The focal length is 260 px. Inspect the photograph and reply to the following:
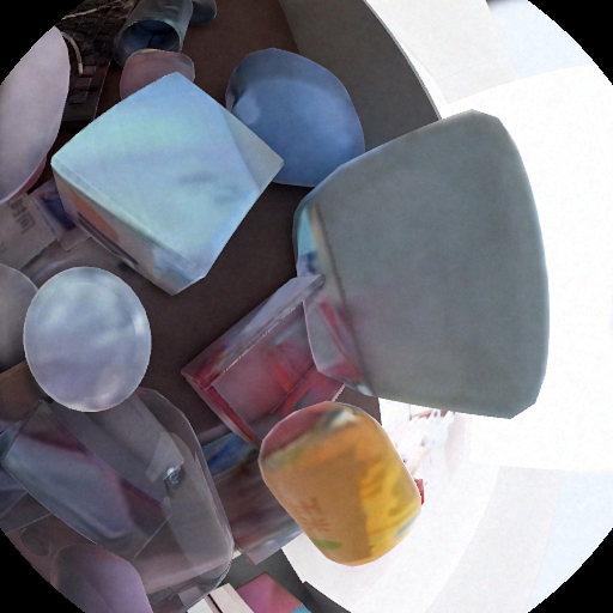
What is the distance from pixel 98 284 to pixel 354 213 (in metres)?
0.159

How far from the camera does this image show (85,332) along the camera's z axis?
74 millimetres

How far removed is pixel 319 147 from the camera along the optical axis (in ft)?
0.642

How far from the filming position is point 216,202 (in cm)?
12.9

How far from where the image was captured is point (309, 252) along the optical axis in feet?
0.739

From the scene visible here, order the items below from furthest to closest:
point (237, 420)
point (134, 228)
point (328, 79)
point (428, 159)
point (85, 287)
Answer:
point (328, 79)
point (237, 420)
point (428, 159)
point (134, 228)
point (85, 287)

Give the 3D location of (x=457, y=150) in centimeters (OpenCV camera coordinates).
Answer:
(8.2, -8.4, 10.6)

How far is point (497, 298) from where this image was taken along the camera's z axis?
0.107 metres

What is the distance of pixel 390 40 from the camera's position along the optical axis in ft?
0.682

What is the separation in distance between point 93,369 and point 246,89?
0.241 m

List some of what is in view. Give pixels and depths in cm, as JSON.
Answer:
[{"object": "pale box", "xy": [182, 147], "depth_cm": 11.5}, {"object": "yellow snack container", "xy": [331, 439], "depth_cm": 13.9}, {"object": "large pale rounded block", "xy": [456, 236], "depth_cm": 12.0}, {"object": "red container", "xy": [275, 366], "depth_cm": 23.1}]

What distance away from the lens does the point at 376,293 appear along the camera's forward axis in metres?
0.170

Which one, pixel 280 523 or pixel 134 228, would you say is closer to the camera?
pixel 134 228

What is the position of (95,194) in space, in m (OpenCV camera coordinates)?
(-0.100, -0.053, 0.087)

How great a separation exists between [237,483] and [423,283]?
177 mm

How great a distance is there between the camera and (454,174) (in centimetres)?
11.2

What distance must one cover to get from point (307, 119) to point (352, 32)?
11.18 inches

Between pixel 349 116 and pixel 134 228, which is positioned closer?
pixel 134 228
